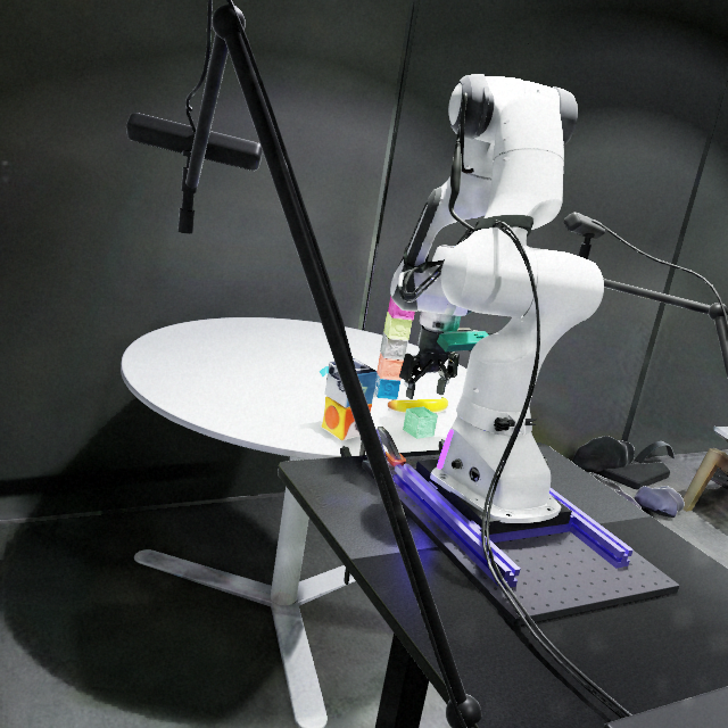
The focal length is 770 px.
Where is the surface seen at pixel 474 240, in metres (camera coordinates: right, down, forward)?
(0.166, -0.184, 1.151)

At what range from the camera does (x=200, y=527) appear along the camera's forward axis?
2.596 meters

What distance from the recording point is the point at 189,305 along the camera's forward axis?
8.081ft

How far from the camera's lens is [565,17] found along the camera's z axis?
2.704 metres

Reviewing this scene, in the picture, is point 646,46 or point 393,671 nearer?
point 393,671

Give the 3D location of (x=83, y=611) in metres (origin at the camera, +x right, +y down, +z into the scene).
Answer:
(-0.769, 0.678, 2.112)

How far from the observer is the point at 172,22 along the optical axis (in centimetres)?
215.4

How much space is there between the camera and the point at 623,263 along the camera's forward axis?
3237mm

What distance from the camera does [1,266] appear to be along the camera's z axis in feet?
7.134

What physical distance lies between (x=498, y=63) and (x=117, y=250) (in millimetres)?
1430

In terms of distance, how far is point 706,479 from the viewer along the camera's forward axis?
320.5cm

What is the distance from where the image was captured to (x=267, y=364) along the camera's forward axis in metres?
2.066

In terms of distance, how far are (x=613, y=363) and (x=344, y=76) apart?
1.780 meters

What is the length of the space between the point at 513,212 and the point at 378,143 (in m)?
1.511

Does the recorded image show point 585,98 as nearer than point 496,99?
No

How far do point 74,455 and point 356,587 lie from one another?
0.992 metres

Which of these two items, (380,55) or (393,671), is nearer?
(393,671)
